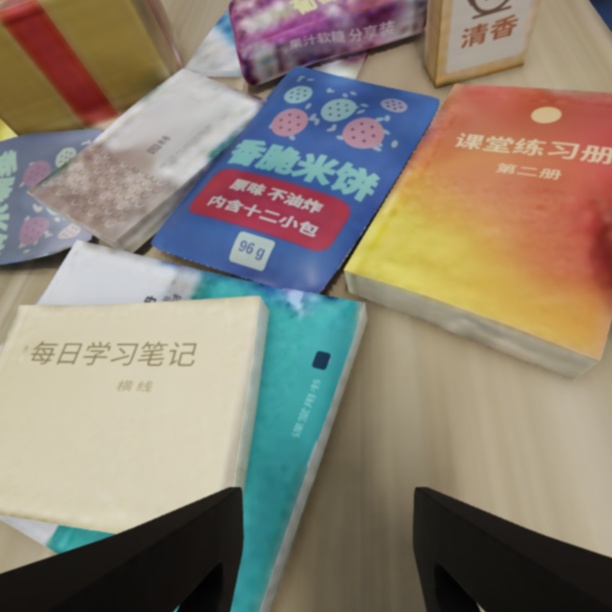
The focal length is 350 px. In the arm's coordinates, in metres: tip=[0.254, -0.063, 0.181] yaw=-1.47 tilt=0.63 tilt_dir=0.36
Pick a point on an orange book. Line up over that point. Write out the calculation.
Orange book: at (473, 253)
Spot straight below the gripper: (371, 513)
Offset right in the picture ≈ 0.075 m
Offset up in the picture ≈ 0.144 m
Picture right, in the arm's axes = (cos(yaw), sin(yaw)) = (cos(-1.47), sin(-1.47)) = (0.101, -0.995)
Picture up, in the arm's axes = (-sin(yaw), cos(yaw)) = (0.995, 0.101)
Move = offset right * picture right + offset up * picture up = 0.075 * (0.101, -0.995) + 0.144 * (0.995, 0.101) = (0.151, -0.060) m
New position = tip + move = (0.254, -0.063) + (0.151, -0.060) = (0.405, -0.123) m
Length of the move = sqrt(0.151^2 + (-0.060)^2) = 0.162 m
Lined up before moving (within 0.02 m)? 0.162 >= 0.02, so no
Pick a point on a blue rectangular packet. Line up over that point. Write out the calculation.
Blue rectangular packet: at (298, 236)
Spot straight below the gripper: (371, 513)
Offset right in the picture ≈ -0.040 m
Offset up in the picture ≈ 0.179 m
Picture right, in the arm's axes = (cos(yaw), sin(yaw)) = (cos(-1.47), sin(-1.47)) = (0.101, -0.995)
Picture up, in the arm's axes = (-sin(yaw), cos(yaw)) = (0.995, 0.101)
Move = offset right * picture right + offset up * picture up = -0.040 * (0.101, -0.995) + 0.179 * (0.995, 0.101) = (0.174, 0.058) m
New position = tip + move = (0.254, -0.063) + (0.174, 0.058) = (0.428, -0.005) m
Length of the move = sqrt(0.174^2 + 0.058^2) = 0.183 m
Lined up before moving (within 0.02 m)? 0.183 >= 0.02, so no
